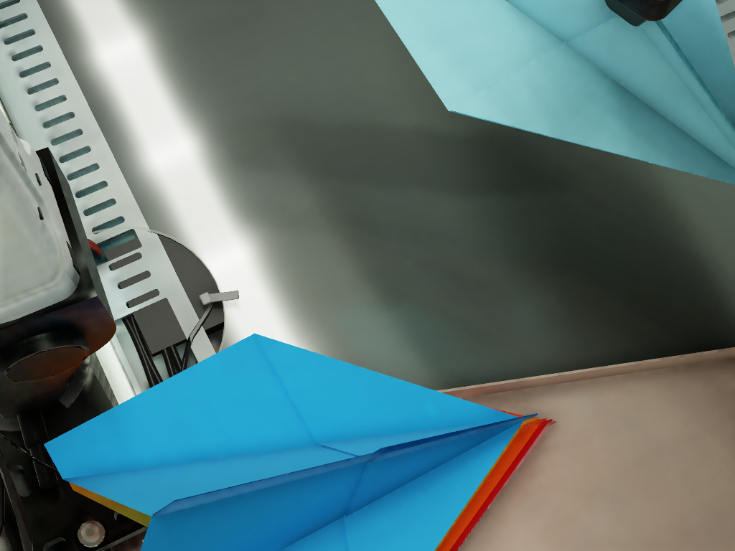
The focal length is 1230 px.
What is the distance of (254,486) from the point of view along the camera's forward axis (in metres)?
0.464

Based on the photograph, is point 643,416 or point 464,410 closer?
point 464,410

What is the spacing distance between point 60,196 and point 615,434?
0.980ft

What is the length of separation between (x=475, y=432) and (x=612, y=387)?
4.37 inches

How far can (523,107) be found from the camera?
1.549 ft

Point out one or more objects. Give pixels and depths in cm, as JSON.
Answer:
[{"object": "blue paper plane", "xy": [373, 463], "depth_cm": 50.9}]

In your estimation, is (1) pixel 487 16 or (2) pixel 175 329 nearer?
(1) pixel 487 16

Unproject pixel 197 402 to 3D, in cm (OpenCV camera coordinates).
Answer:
(-7.1, 5.4, 51.8)

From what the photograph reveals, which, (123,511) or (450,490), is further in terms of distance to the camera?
(450,490)

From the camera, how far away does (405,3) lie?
18.68 inches

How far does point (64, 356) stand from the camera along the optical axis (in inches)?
19.28

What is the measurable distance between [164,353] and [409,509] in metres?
0.161

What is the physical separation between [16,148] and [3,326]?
8.2 cm

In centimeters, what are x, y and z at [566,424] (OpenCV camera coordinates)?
(9.9, 7.4, 61.3)

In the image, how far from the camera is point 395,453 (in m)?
0.509

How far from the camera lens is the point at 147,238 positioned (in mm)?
637

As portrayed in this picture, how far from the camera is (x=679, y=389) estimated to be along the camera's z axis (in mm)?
623

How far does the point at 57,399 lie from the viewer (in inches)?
23.15
